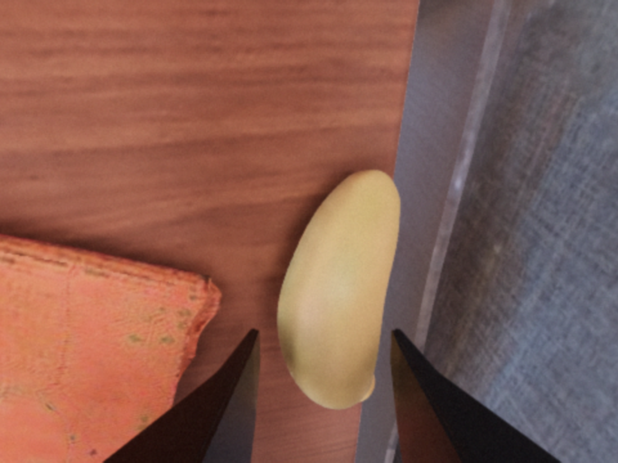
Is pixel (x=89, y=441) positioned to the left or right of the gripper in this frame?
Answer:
left
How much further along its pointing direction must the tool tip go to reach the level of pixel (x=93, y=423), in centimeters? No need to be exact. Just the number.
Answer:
1
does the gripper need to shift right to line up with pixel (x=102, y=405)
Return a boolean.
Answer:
False
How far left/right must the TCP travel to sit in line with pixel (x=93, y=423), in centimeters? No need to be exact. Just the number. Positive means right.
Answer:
-8
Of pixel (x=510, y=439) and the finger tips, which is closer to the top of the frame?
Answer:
The finger tips
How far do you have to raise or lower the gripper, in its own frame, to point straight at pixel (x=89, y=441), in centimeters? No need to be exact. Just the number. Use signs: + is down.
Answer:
4
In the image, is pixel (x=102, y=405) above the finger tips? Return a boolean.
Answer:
False
